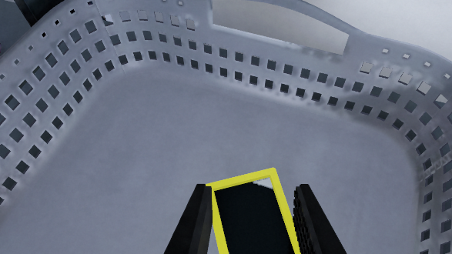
<question>The distance from the gripper fingertips to the grey basket @ [187, 129] is what?
1. 0.041 metres
2. 0.155 metres
3. 0.063 metres
4. 0.099 metres</question>
<answer>4</answer>
